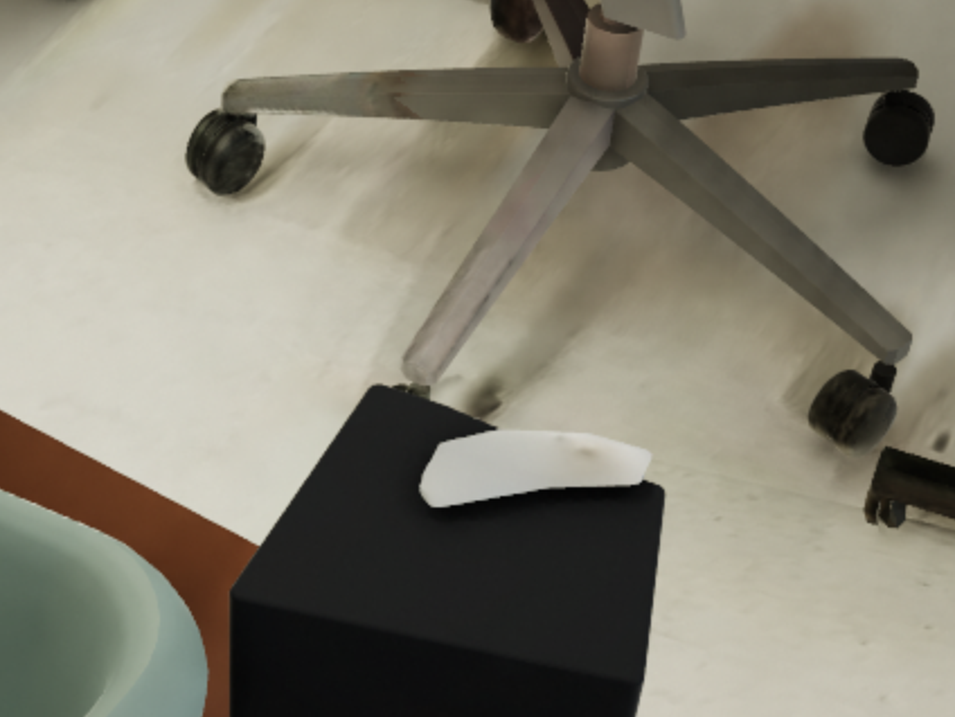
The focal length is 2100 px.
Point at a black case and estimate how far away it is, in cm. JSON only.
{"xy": [469, 643], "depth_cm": 63.7}
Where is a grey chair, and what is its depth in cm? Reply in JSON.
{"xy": [598, 95], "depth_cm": 181.1}
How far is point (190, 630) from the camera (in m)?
0.617
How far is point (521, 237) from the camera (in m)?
1.736
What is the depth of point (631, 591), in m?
0.654
